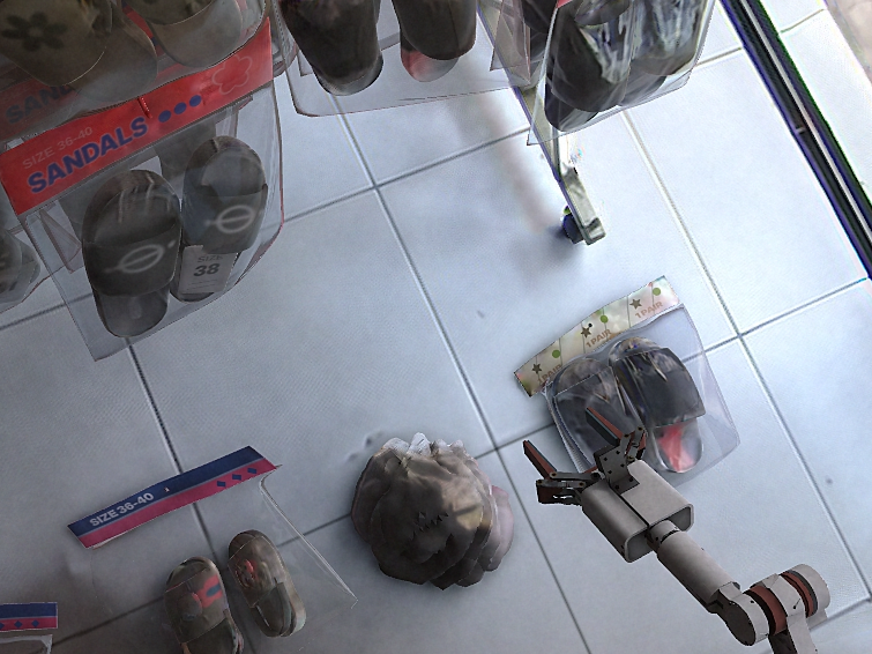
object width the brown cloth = 0.21 meters
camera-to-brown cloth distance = 1.31 meters
